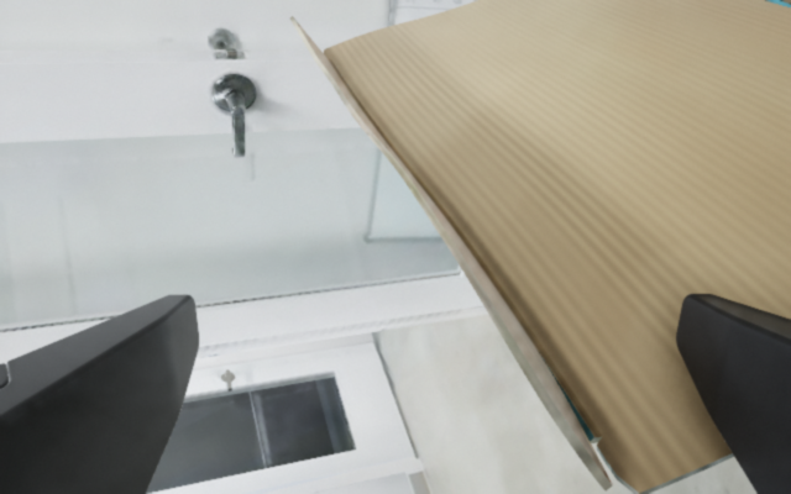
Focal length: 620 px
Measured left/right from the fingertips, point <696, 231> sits 6.1 cm to the right.
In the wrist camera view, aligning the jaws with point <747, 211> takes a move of 7.3 cm to the right and 1.0 cm up.
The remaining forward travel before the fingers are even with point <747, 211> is 3.4 cm.
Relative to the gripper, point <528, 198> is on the right.
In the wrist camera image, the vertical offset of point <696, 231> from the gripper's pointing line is 0.6 cm up.
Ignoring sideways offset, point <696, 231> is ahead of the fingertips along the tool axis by 3.2 cm.
